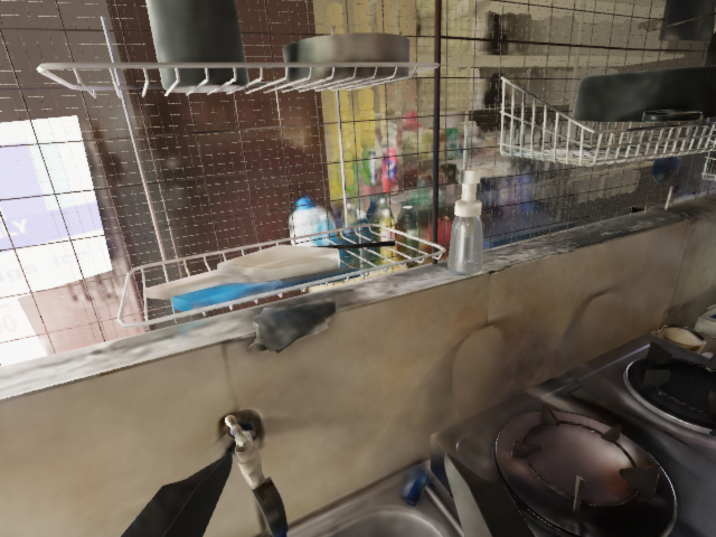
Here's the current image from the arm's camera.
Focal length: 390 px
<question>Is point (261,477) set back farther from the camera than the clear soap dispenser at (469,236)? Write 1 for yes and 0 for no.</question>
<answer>0</answer>
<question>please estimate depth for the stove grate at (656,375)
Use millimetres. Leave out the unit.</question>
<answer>674</answer>
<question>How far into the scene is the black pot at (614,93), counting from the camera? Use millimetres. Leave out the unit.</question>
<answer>598</answer>
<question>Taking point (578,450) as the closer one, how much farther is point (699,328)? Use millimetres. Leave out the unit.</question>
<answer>383</answer>
